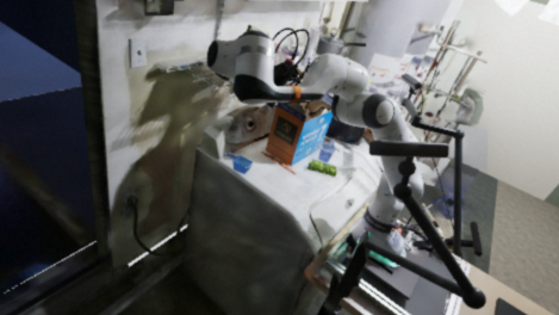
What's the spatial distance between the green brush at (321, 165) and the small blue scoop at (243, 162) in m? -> 0.37
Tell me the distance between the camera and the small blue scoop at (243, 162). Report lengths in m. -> 1.43
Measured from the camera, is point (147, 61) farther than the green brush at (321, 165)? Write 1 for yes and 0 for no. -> 0
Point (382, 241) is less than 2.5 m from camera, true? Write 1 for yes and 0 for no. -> 1
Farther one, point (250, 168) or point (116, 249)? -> point (116, 249)
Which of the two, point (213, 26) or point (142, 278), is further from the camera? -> point (142, 278)
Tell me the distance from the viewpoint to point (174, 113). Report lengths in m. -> 1.58
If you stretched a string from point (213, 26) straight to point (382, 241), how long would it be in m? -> 1.19
